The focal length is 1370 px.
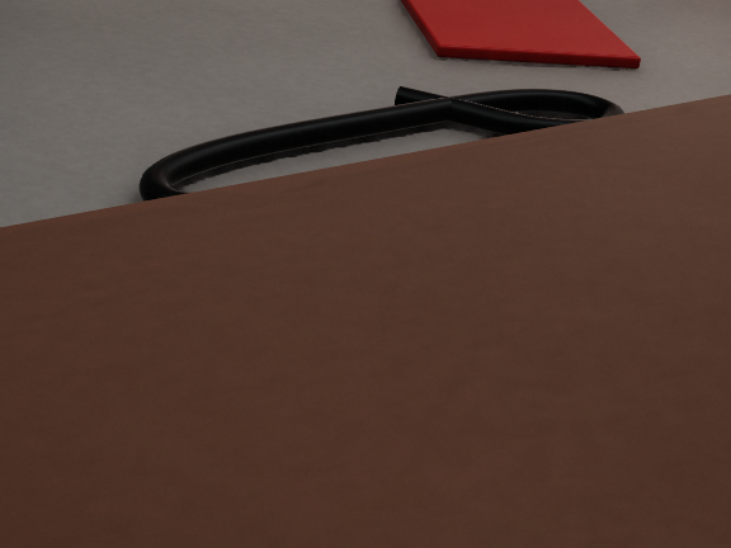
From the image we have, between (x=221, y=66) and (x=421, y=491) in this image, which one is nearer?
(x=421, y=491)

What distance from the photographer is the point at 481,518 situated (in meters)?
0.186

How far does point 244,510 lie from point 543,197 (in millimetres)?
131

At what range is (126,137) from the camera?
329 millimetres

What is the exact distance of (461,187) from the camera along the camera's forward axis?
0.291 meters

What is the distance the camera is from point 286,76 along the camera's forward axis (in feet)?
1.256

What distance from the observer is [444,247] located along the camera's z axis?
262mm

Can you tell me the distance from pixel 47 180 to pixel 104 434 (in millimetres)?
120

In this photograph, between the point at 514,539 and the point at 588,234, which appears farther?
the point at 588,234

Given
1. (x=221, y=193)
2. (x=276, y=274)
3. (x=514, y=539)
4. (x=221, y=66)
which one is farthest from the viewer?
(x=221, y=66)

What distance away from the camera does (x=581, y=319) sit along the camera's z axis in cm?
24.2

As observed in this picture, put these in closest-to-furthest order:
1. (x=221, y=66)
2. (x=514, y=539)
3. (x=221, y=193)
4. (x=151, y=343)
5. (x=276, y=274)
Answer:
(x=514, y=539)
(x=151, y=343)
(x=276, y=274)
(x=221, y=193)
(x=221, y=66)

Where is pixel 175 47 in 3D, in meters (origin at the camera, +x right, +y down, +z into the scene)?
(-0.055, -0.065, 0.395)

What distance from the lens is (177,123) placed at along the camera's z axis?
13.42 inches

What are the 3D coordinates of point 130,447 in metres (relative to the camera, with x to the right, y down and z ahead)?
(-0.033, 0.024, 0.192)

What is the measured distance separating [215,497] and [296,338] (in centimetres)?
4.7

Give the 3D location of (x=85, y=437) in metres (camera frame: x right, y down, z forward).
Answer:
(-0.039, 0.023, 0.192)

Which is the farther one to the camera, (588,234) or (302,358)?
(588,234)

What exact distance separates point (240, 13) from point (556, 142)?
149 mm

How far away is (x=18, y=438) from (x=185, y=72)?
7.93 inches

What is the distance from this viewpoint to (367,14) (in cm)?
44.8

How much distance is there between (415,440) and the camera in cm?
20.1
